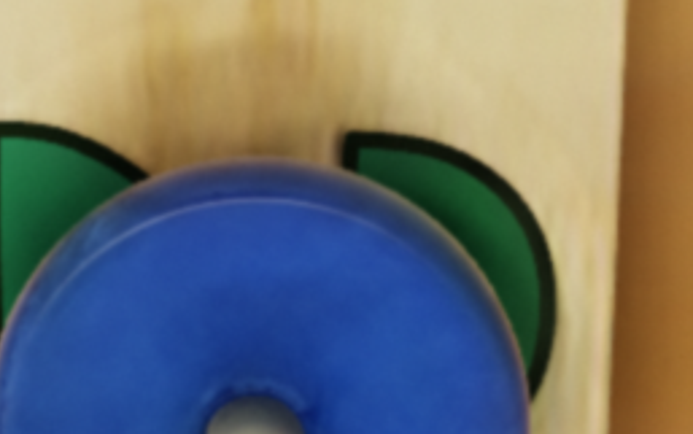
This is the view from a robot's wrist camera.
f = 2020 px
Which sits further from the lens, pixel <643, 346> or the blue round block at <222, 254>?
A: the blue round block at <222, 254>
B: pixel <643, 346>
=> B
Camera-to-pixel <359, 117> range?
A: 145 mm
B: 77 mm
=> A
What's the z-distance of pixel <200, 311> from the camera?
A: 136 mm
B: 195 mm
=> A
Find the distance between the blue round block at <222, 254> and pixel <200, 311>.
=> 4 mm.
What's the distance from my viewpoint to pixel <182, 114>?
A: 144 mm
B: 54 mm
C: 89 mm
=> A
Depth to pixel <510, 171>, please.
A: 146 mm
B: 390 mm
C: 637 mm
D: 239 mm
=> A
At what distance from the camera does pixel <295, 270> appear?
A: 136 mm
B: 85 mm
=> A
